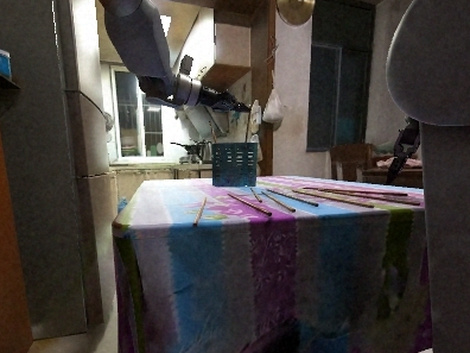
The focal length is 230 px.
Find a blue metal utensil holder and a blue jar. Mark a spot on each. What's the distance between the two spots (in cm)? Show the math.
Blue metal utensil holder: at (228, 171), depth ≈ 75.1 cm
Blue jar: at (0, 60), depth ≈ 80.0 cm
Difference in the image plane ≈ 86.4 cm
Depth difference = 80.0 − 75.1 = 4.9 cm
Total distance = √(difference in the image plane² + depth difference²) = √(86.4² + 4.9²) = 86.5 cm
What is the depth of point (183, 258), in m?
0.337
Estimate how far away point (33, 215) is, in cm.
99.4
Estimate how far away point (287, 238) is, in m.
0.367
